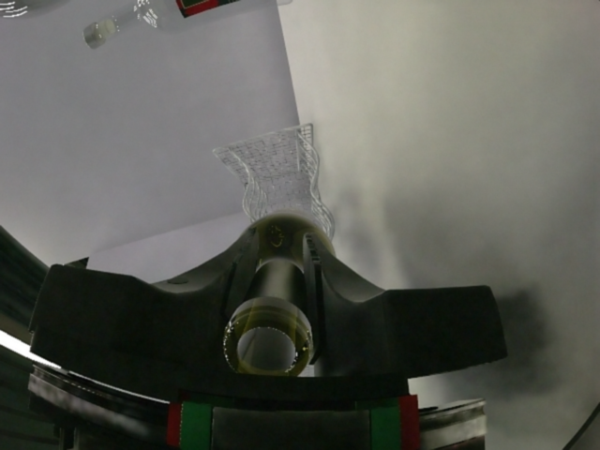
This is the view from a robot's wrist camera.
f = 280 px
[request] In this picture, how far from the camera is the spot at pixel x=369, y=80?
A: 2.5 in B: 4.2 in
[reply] B
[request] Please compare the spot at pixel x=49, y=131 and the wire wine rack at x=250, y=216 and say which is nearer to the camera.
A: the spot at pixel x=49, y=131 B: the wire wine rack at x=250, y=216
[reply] B
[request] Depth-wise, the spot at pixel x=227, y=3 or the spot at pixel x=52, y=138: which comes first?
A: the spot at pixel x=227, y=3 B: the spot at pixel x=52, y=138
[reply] A
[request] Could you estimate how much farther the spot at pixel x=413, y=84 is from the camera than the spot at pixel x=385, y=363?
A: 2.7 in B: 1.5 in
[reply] B
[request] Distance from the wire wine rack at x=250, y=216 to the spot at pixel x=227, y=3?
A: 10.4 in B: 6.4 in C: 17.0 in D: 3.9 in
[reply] A
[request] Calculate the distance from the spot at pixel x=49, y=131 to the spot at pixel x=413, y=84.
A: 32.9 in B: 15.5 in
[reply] A
